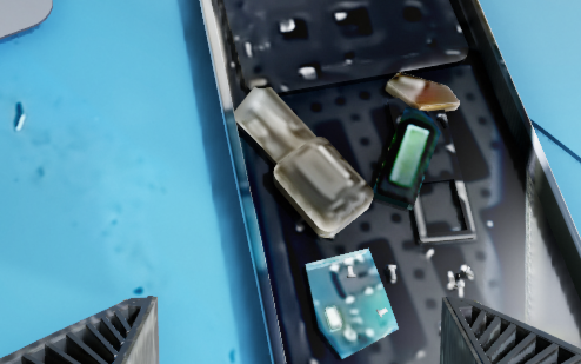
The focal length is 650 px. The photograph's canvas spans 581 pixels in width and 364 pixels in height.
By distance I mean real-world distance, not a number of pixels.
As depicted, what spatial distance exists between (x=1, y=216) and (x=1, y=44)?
0.051 meters

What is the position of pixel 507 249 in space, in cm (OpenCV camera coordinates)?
(5.3, 1.6, 15.9)

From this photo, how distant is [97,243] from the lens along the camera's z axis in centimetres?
15.8

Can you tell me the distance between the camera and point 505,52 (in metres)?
0.184

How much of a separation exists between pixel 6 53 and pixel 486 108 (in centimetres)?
13.2

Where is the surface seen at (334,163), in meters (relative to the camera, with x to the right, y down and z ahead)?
(0.011, -0.005, 0.159)

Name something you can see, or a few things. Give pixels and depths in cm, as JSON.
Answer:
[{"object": "small teal block", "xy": [352, 313], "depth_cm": 14.8}, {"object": "small stepped block", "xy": [302, 177], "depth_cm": 15.7}]

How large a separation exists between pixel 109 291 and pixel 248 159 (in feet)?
0.151

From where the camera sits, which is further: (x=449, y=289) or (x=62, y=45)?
(x=62, y=45)

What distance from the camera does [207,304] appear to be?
0.153 meters

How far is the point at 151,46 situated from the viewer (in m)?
0.181

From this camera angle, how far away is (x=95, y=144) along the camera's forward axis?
0.168 metres

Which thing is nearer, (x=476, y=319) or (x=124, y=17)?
(x=476, y=319)

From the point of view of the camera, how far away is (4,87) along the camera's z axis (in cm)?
17.3

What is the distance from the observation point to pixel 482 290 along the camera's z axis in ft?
0.505

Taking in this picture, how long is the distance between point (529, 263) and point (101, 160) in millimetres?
110

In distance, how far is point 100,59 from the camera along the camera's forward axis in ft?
0.585

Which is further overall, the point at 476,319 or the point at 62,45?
the point at 62,45
